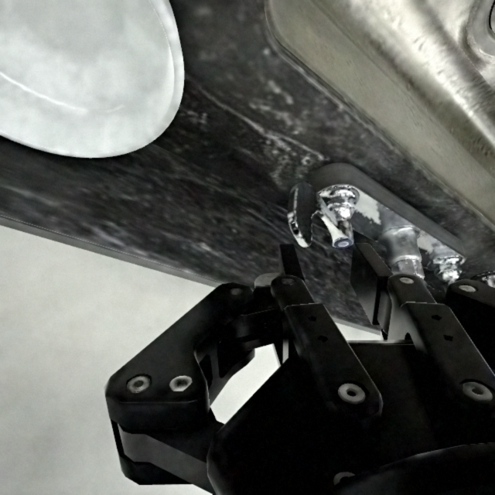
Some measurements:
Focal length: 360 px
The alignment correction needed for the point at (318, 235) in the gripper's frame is 37 millimeters right and 62 millimeters down.
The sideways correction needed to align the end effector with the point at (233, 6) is 45 millimeters left.
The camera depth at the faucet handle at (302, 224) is 211 millimeters.
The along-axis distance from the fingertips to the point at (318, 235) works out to 209 millimeters.
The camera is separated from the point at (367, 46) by 340 millimeters.
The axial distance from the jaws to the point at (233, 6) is 76 millimeters.
